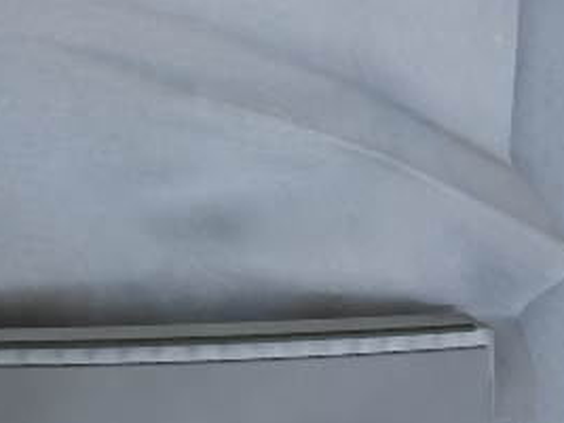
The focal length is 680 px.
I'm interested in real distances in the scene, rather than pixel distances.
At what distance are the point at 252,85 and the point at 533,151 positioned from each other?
0.350ft

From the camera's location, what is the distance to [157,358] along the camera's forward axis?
0.517 ft

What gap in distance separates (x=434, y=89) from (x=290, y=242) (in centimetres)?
7.4

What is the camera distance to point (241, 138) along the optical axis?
187mm

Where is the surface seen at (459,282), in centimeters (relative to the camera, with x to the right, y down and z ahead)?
(5.2, 2.0, 19.3)

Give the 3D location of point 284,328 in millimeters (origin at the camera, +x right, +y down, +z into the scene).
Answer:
(1, 30, 173)

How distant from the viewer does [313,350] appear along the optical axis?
0.540ft

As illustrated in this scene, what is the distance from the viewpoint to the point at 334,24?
0.216 metres

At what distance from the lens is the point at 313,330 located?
17.1 centimetres

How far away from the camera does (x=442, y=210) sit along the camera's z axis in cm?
19.0

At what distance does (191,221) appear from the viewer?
19.8 centimetres

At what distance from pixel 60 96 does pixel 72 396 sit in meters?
0.081

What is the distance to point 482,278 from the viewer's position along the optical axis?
0.636ft

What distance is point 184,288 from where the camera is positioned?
0.189 m

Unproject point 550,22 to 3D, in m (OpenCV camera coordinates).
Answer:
(0.107, -0.074, 0.247)
